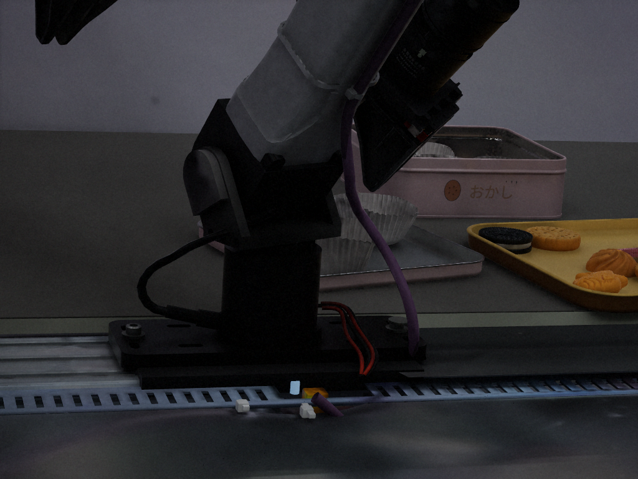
[request] I want the one farther from the camera, the point at (319, 357) or the orange round cookie at pixel (569, 238). Reply in plain English.
[reply] Out of the point at (319, 357) and the orange round cookie at pixel (569, 238), the one further from the camera is the orange round cookie at pixel (569, 238).
[request] Depth reading at the point at (23, 221)? Measure in metres. Reply in plain English.
[reply] Along the camera's viewing axis, the point at (23, 221) is 1.24 m out.
[request] So how far is the point at (319, 357) from the orange round cookie at pixel (569, 238)? Measure in metres. Reply in plain English.
[reply] Taking depth into account, the point at (319, 357) and the orange round cookie at pixel (569, 238) are 0.40 m apart.
